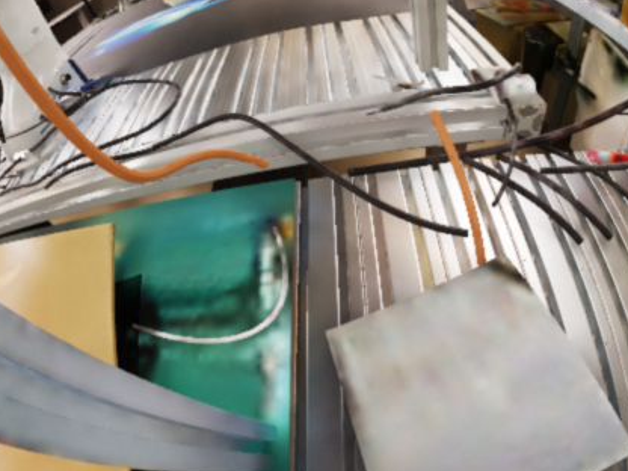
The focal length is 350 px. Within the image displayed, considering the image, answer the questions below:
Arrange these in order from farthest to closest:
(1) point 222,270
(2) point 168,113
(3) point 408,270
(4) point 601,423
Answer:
(2) point 168,113
(1) point 222,270
(3) point 408,270
(4) point 601,423

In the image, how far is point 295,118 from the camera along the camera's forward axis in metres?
0.318

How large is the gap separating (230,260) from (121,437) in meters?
0.203

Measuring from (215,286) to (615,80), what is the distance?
1.231 m

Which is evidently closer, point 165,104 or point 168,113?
point 168,113

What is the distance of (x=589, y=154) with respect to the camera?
247 mm

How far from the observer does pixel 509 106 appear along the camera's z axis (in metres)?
0.260

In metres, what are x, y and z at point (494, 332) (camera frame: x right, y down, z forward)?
(0.105, 0.056, 0.182)

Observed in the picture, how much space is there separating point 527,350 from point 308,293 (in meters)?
0.152

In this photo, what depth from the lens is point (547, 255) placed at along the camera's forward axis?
0.227m

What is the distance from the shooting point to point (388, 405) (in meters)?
0.172

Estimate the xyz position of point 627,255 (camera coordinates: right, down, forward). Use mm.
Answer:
(262, 17, 214)

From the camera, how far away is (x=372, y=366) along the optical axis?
0.613 ft

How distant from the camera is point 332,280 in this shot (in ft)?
0.831

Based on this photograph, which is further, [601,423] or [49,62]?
[49,62]

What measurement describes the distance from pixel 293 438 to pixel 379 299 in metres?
0.109

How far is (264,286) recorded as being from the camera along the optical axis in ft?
0.845
